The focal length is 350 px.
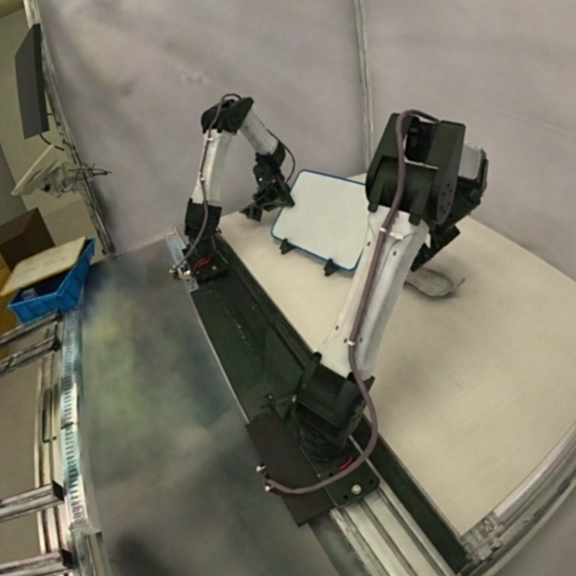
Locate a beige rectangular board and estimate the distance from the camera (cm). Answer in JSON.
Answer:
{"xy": [60, 257], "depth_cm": 92.9}

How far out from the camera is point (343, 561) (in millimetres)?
373

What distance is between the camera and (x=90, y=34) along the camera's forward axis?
70.1 centimetres

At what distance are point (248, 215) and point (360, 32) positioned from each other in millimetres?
822

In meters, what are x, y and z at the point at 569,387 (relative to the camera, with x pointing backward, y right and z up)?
(-0.473, 0.521, -0.173)

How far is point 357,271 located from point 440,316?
373 mm

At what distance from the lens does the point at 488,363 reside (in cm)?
55.4

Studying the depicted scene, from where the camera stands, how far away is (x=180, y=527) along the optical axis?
0.390 m

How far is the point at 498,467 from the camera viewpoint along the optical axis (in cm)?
40.0

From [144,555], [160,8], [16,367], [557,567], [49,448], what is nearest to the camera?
[557,567]

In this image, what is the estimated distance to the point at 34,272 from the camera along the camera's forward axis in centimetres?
88.8

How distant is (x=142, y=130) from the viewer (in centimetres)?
93.9

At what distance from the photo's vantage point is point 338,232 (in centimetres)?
81.7

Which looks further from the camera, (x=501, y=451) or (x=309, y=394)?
(x=501, y=451)

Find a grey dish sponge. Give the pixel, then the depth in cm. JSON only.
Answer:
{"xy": [430, 279], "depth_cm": 73.2}

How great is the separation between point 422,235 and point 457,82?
0.810 metres

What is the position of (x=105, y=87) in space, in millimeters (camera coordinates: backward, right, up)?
(-812, -533, 604)

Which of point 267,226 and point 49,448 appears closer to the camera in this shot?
point 49,448

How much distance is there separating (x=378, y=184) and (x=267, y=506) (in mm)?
439
